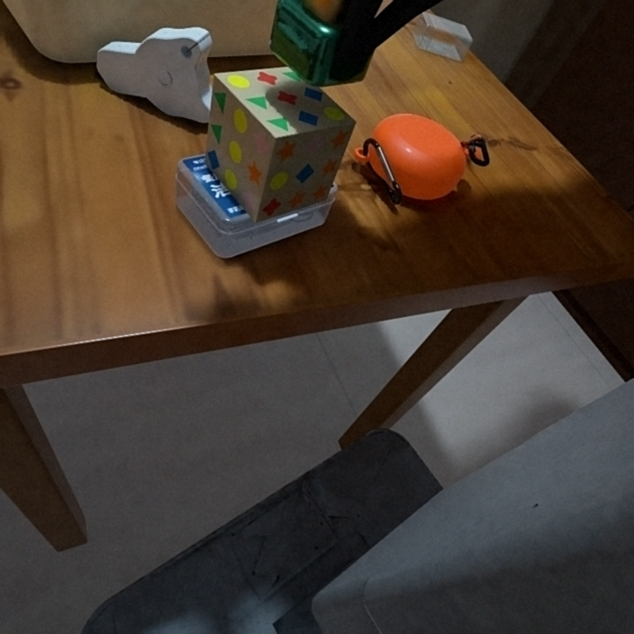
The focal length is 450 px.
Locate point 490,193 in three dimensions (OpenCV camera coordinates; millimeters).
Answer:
(157, -111, 408)

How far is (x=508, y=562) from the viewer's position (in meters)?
0.14

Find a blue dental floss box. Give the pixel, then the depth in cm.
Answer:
[215,209], 25.2 cm

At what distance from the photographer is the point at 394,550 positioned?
10.88 inches

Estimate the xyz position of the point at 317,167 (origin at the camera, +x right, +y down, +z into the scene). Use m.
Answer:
(0.000, -0.083, 0.251)

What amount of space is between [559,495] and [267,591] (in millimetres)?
508

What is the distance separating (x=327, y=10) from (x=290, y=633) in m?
0.55

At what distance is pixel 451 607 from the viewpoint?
16.7 cm

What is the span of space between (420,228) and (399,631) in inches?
10.15

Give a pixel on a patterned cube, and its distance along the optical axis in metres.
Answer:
(286, 145), 0.221 metres

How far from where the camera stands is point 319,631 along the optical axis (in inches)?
15.77

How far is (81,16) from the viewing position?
0.32m

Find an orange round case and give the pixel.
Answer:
(396, 161)

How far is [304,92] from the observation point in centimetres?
24.5

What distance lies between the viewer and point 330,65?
0.664ft

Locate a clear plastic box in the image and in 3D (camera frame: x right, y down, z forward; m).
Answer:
[452,36], at (0.166, -0.342, 0.552)

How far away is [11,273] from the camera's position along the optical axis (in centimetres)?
22.8

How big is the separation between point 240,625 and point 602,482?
20.90 inches

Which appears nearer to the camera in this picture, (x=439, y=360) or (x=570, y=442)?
(x=570, y=442)

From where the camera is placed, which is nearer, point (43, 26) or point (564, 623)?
point (564, 623)

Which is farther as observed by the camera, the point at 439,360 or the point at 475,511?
the point at 439,360
